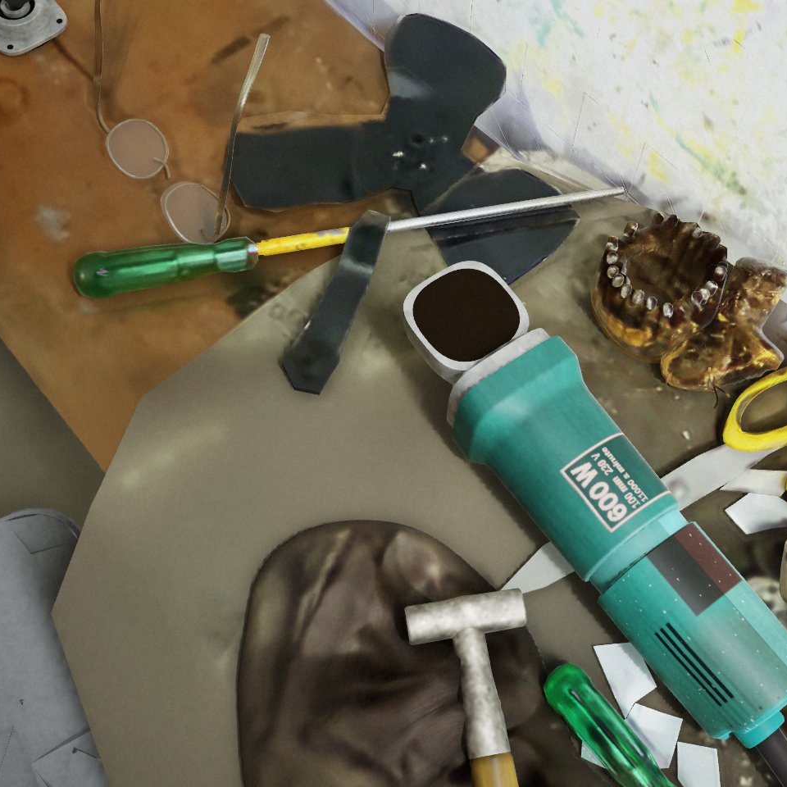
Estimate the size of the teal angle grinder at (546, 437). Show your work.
Actual span ≈ 12.3 cm
Edge pixels: (493, 372), (642, 555)
Span in the image = √((642 − 493)² + (555 − 372)²) = 236 px
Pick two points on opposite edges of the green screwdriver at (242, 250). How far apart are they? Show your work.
Actual span ≈ 17.1 cm
Edge pixels: (73, 279), (347, 233)
Span in the image = √((347 − 73)² + (279 − 233)²) = 278 px
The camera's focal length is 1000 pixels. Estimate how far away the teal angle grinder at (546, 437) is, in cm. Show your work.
Depth = focal length × actual span ÷ span in the image = 1000 × 12.3 ÷ 236 = 52.1 cm
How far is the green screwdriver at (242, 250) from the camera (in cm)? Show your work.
Depth = focal length × actual span ÷ span in the image = 1000 × 17.1 ÷ 278 = 61.5 cm
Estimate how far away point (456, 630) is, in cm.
51.5
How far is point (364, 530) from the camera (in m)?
0.566
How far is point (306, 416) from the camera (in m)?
0.609
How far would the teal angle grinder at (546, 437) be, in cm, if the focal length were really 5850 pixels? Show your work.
Depth = focal length × actual span ÷ span in the image = 5850 × 12.3 ÷ 236 = 304.9 cm
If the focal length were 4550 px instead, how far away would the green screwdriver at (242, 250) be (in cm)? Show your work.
Depth = focal length × actual span ÷ span in the image = 4550 × 17.1 ÷ 278 = 279.9 cm
